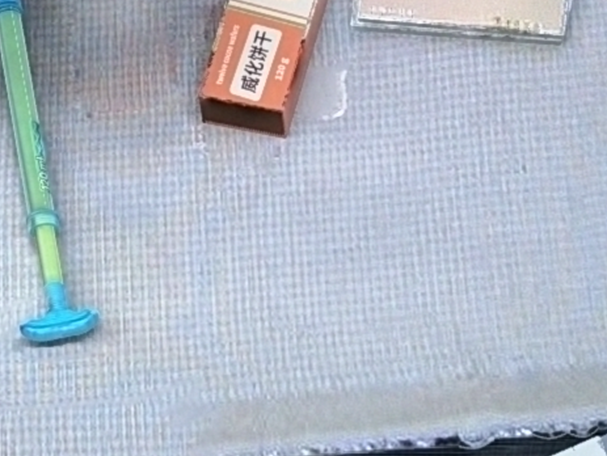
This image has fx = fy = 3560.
Is distance camera to the spot at pixel (3, 110) smaller than 1 m? -> No.
Quick one: depth of the spot at pixel (70, 451)? -> 3.26 m.
How far is it from the spot at pixel (231, 302) over to the orange biscuit box at (240, 84)? -> Close to 0.22 m.
Can you tell how far the orange biscuit box at (240, 84) is from the camera? -> It's 3.42 m away.
Is the spot at pixel (353, 136) in excess of 1.7 m from the lens? -> Yes.
For this image, determine the depth of the spot at pixel (146, 250). -> 3.36 m or so.
how far away is the spot at pixel (231, 302) from the camera in this shot -> Approximately 3.33 m.
